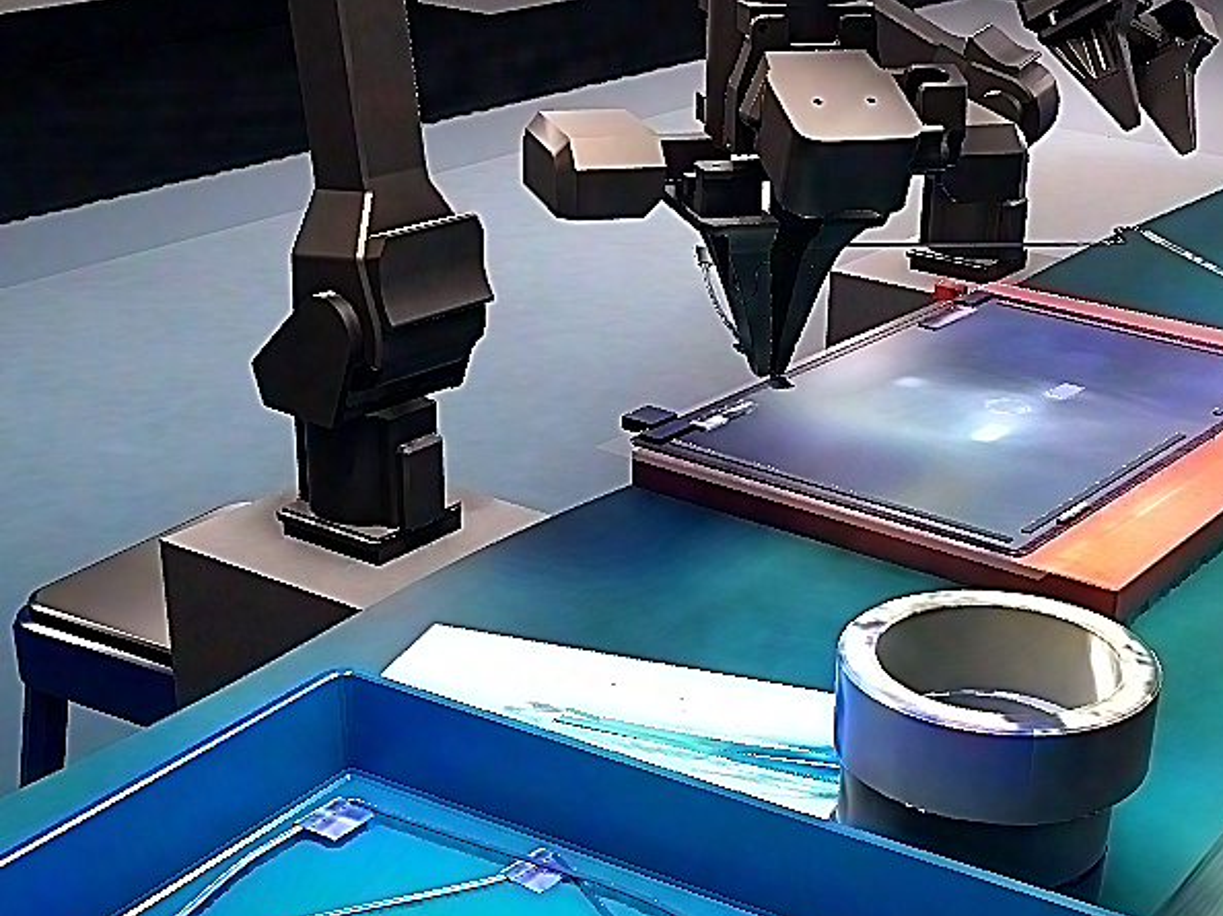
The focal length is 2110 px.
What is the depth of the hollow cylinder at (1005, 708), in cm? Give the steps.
Actual size ≈ 10.7 cm
Endpoints: (836, 691), (1154, 723)
Apparent size = √((1154 − 836)² + (723 − 691)²) = 320 px
Distance from the camera = focal length × actual size / apparent size = 2110 × 10.7 / 320 = 70.6 cm
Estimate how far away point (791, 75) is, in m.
0.739
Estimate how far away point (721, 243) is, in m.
0.821
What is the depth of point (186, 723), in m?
0.839
